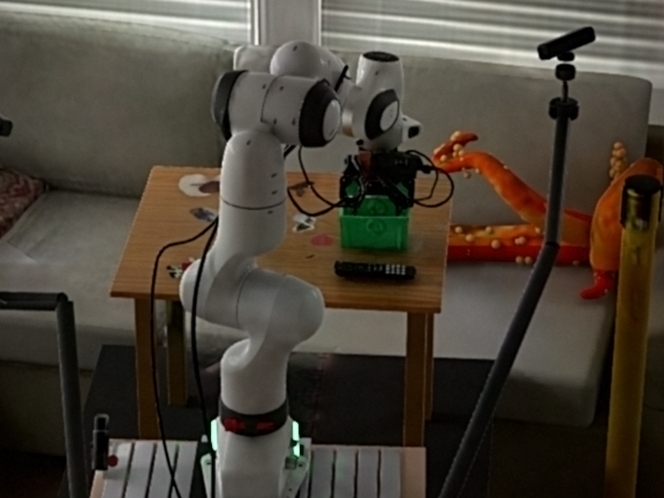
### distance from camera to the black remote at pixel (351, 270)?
approx. 4.38 m

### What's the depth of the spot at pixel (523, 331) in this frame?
approx. 3.94 m

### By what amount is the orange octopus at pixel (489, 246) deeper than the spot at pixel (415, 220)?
approx. 0.93 m

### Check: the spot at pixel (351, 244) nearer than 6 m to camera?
yes

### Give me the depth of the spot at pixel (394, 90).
approx. 4.31 m

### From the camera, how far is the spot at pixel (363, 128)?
approx. 4.25 m

